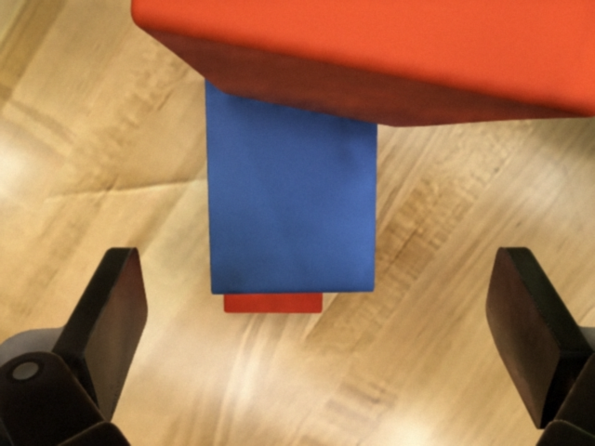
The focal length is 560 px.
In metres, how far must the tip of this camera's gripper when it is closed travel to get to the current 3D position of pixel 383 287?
0.10

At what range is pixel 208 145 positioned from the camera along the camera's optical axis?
118mm

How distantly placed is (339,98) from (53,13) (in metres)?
0.19

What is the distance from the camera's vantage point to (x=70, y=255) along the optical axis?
9.37 inches

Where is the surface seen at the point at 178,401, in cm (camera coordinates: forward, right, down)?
(25.1, -5.4, 8.1)

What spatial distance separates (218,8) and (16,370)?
0.251 feet

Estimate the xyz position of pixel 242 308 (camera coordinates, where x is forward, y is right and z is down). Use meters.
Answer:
(0.204, -0.020, 0.031)

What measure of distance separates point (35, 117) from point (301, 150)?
0.511 feet

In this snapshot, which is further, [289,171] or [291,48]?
[289,171]

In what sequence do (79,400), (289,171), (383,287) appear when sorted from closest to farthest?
(79,400)
(289,171)
(383,287)

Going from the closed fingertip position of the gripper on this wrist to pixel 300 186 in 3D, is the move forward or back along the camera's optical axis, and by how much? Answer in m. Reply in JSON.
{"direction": "back", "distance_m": 0.029}

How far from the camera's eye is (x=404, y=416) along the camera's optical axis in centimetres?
25.5

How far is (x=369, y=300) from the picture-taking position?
0.801 ft

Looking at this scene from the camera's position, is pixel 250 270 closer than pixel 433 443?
Yes

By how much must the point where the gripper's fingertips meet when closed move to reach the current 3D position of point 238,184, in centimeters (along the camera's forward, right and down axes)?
(-2.9, -1.8, -1.6)

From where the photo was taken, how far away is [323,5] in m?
0.04

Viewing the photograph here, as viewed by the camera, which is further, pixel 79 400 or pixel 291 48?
pixel 79 400

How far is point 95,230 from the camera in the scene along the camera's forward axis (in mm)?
236

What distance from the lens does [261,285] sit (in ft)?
0.41

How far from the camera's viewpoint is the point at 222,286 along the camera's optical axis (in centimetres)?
12.4

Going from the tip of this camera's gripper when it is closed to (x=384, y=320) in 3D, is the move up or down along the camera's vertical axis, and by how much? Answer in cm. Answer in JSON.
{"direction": "down", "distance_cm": 3.5}

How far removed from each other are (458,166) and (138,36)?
0.14 m

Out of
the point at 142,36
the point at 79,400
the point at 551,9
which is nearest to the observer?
the point at 551,9

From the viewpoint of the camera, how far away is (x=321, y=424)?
255 millimetres

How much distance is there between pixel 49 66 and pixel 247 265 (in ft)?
0.50

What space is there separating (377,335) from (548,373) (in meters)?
0.14

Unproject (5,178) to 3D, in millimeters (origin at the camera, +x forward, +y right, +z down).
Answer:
(232, -122, -18)
